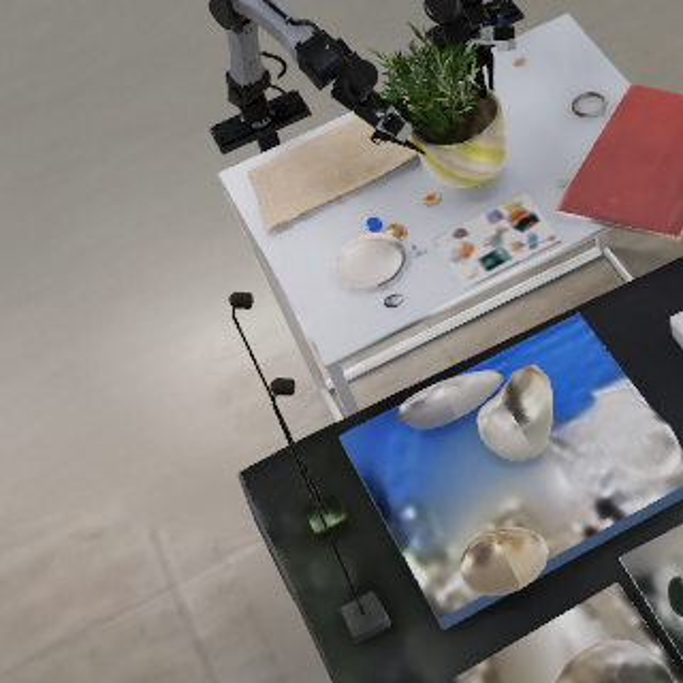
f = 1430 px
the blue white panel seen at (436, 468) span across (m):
0.5
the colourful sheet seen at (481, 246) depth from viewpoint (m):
2.7
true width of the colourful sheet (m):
0.2
